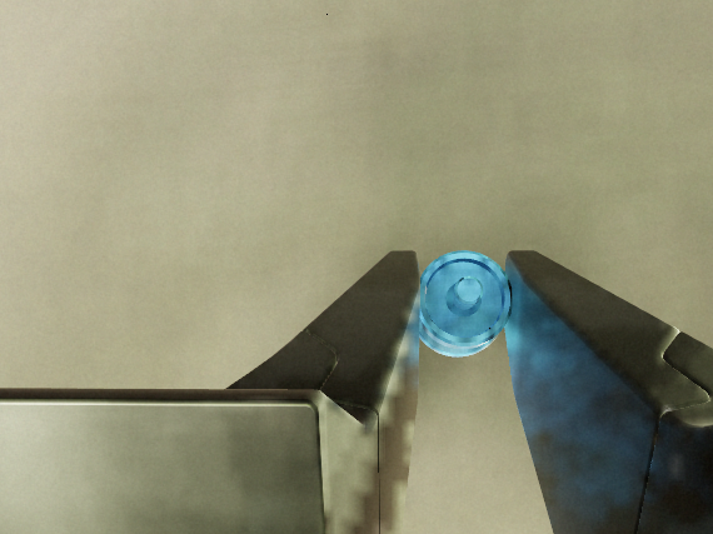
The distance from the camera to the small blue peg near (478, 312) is 104 mm.
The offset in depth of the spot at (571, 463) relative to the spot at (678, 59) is -92 mm.
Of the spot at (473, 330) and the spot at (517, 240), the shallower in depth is the spot at (473, 330).
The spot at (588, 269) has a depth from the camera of 164 mm.
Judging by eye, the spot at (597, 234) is 166 mm from the camera.
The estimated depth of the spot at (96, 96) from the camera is 177 mm.
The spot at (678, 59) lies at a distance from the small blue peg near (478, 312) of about 105 mm.
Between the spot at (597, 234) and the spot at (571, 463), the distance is 94 mm.
